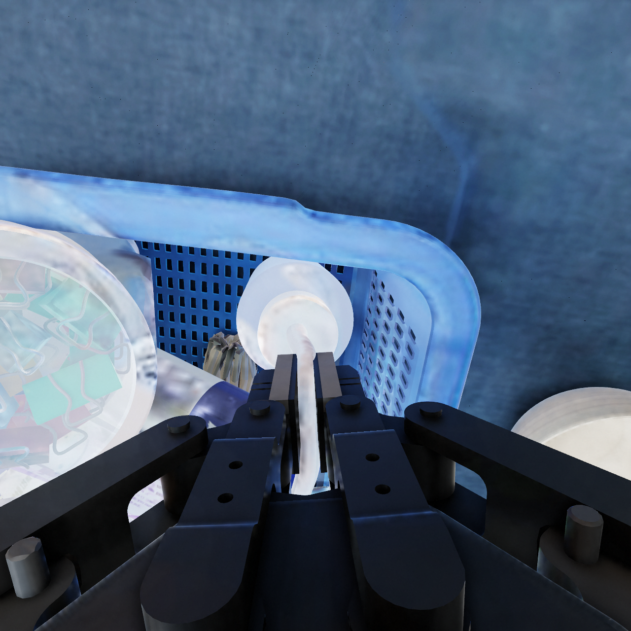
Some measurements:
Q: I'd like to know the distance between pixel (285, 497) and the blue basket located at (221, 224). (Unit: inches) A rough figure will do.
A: 4 inches
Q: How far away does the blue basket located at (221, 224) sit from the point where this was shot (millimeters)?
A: 163 millimeters
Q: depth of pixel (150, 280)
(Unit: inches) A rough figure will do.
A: 9 inches
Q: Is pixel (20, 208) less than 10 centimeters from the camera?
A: no
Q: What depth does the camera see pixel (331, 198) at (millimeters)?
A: 259 millimeters
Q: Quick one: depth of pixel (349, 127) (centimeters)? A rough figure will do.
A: 24 centimeters
